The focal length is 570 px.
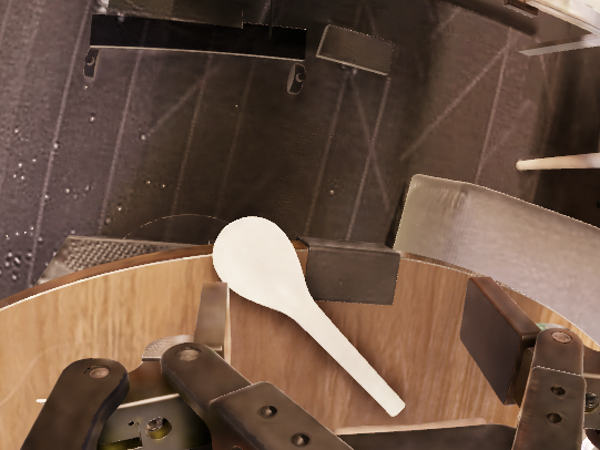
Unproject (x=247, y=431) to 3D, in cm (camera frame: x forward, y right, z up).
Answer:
(8.6, -0.8, -3.3)

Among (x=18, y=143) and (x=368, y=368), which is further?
(x=18, y=143)

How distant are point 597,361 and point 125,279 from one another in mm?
210

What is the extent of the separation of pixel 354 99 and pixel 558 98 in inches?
25.07

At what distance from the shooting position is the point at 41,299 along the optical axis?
0.255 metres

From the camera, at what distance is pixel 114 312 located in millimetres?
265

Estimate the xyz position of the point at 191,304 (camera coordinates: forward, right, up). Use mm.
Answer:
(273, -53, -39)

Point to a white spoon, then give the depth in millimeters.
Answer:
[270, 267], 277 millimeters

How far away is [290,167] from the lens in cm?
137.4

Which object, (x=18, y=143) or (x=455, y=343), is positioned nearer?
(x=455, y=343)

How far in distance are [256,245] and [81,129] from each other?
3.625ft

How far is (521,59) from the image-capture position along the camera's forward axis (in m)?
1.483

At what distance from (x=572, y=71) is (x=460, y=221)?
0.812 metres

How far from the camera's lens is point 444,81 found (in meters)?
1.436

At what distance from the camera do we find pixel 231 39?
1.177 meters

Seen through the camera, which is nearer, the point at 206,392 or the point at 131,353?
the point at 206,392

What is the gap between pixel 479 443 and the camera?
0.303 ft

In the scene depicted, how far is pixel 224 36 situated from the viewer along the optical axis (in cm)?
117.3
